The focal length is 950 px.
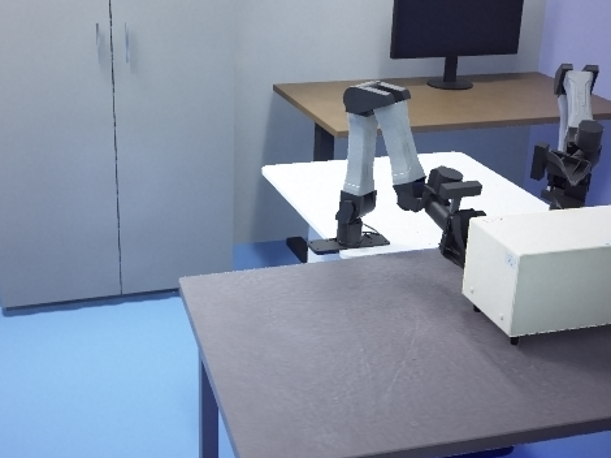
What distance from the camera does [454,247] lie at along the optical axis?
6.748ft

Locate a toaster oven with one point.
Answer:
[519,286]

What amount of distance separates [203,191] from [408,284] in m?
1.635

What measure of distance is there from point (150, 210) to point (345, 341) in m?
1.851

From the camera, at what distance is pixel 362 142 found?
2206 millimetres

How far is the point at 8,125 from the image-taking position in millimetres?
3284

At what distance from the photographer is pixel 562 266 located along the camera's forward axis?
1.834 meters

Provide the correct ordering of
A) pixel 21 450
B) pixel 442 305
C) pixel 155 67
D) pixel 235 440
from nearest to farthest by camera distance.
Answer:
1. pixel 235 440
2. pixel 442 305
3. pixel 21 450
4. pixel 155 67

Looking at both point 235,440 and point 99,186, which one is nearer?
point 235,440

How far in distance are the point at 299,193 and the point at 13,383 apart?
1207 mm

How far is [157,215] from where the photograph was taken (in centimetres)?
359.4

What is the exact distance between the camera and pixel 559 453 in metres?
2.871

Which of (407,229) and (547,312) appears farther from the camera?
(407,229)

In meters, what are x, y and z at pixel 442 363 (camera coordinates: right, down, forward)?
(0.259, 0.255, 1.806)

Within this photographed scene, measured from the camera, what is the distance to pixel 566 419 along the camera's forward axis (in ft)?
5.391

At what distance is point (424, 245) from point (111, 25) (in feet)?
5.086

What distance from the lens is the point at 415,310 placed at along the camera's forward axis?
2013 mm

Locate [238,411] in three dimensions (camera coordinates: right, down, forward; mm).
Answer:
(-115, 312, 1625)
